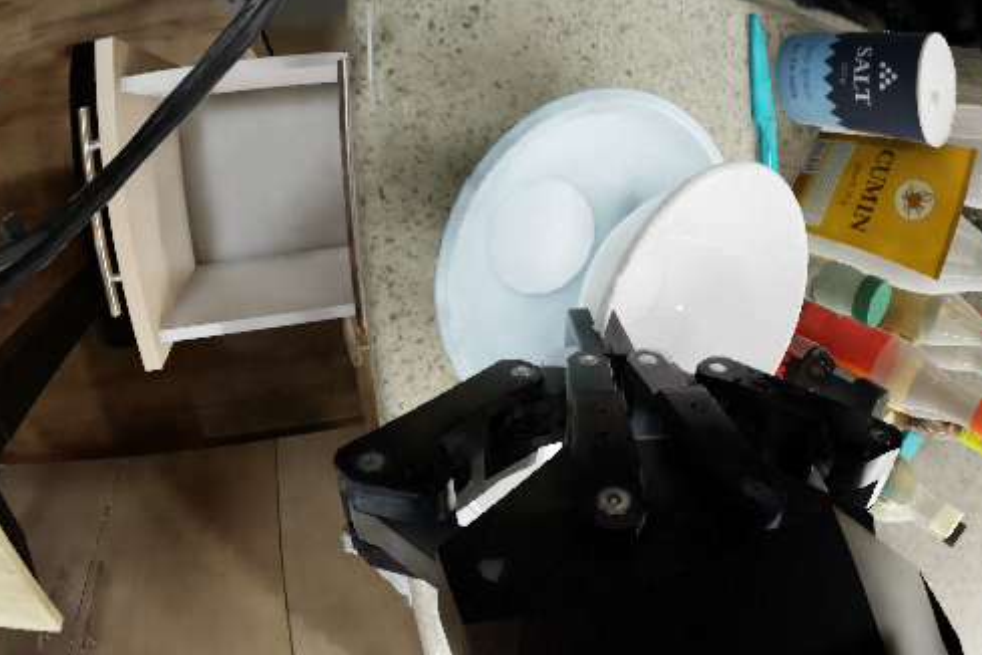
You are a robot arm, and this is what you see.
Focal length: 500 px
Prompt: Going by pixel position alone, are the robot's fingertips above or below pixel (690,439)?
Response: above

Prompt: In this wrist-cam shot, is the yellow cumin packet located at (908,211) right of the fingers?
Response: yes

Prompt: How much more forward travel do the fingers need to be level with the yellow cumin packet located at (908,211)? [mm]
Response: 138 millimeters

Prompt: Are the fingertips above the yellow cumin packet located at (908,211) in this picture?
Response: no

